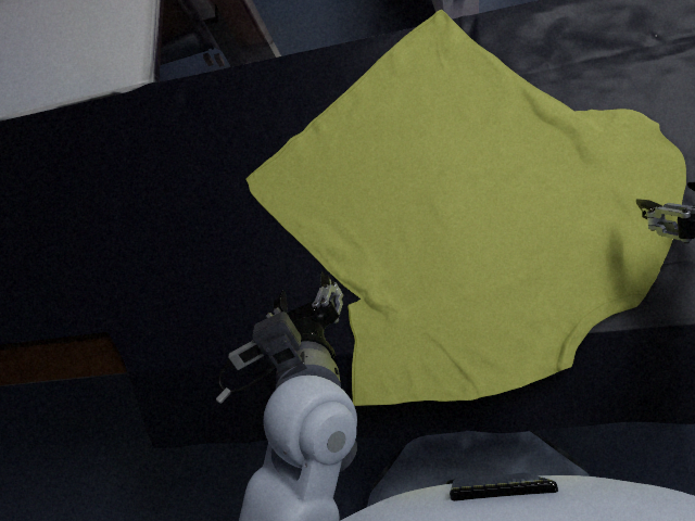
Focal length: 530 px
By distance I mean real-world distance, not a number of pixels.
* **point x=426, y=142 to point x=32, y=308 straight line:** 78 centimetres
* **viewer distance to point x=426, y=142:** 91 centimetres
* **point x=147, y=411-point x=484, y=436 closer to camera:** point x=147, y=411
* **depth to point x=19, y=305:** 97 centimetres
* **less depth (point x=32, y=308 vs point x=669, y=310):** point x=669, y=310
